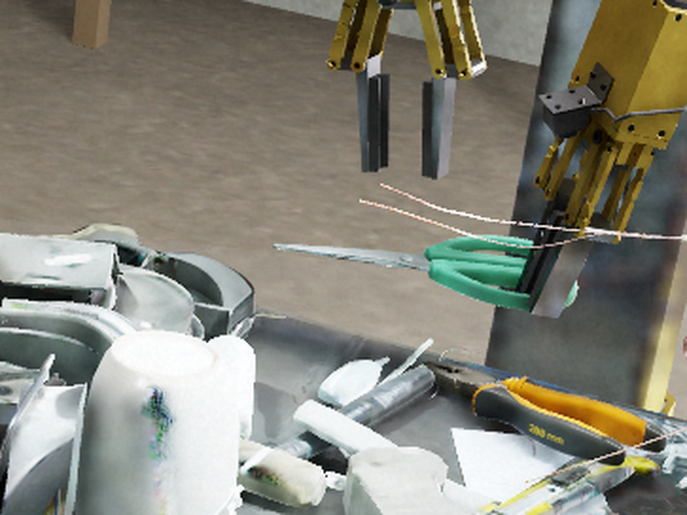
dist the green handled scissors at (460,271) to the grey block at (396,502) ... 0.27 m.
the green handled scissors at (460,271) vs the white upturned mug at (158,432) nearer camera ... The white upturned mug.
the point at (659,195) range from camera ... 1.88 m.
